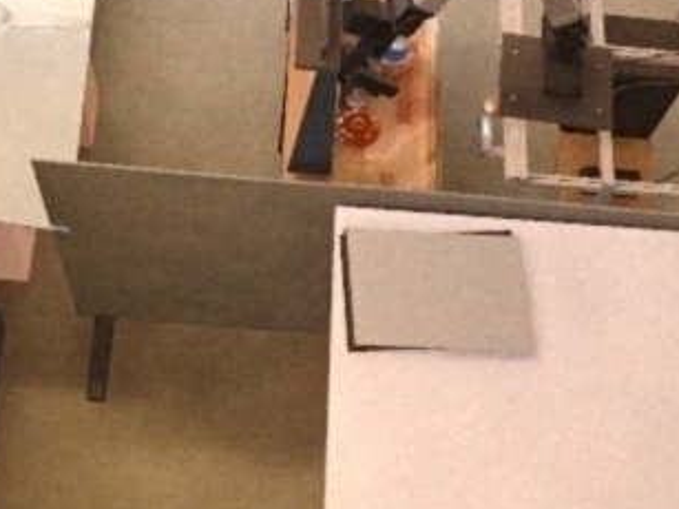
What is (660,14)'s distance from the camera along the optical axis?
310.9 cm

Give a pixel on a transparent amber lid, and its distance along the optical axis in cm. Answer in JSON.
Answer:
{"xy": [363, 133], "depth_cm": 222.7}

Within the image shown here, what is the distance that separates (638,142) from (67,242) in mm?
1342

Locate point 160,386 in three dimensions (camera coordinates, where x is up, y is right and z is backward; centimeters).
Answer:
(-28.8, -39.2, -255.9)

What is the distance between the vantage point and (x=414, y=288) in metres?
1.928

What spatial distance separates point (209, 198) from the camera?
2044 millimetres

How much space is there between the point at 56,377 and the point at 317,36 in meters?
1.071

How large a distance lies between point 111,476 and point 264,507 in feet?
1.076

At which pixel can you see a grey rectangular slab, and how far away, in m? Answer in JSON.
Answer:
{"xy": [397, 299], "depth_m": 1.917}

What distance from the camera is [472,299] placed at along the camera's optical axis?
1.930 m

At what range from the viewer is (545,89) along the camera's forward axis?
2.262 meters

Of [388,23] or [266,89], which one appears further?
[266,89]

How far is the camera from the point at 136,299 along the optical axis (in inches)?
98.40

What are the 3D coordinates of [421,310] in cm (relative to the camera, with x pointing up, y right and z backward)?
(-9.3, 13.5, -191.3)

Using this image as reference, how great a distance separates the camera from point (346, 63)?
214.5cm

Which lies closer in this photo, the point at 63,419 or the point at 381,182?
the point at 381,182

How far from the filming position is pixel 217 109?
2855 mm

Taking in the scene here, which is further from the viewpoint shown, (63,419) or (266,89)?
(266,89)

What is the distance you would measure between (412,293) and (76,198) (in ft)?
2.041
